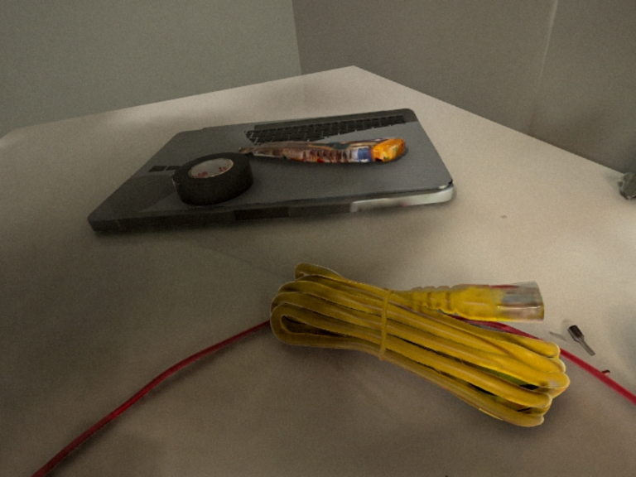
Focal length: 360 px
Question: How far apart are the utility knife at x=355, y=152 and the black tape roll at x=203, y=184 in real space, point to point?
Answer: 13.2 cm.

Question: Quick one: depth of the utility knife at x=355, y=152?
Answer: 31.4 cm.

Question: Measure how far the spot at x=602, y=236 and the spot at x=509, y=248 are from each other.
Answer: 5.9 cm.

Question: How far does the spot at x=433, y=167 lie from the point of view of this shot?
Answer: 29.6 cm.

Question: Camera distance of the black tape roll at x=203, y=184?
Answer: 28.5 cm.

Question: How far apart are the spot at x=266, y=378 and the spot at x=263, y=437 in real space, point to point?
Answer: 2.8 cm.

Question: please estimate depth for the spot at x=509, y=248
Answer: 23.0 cm.

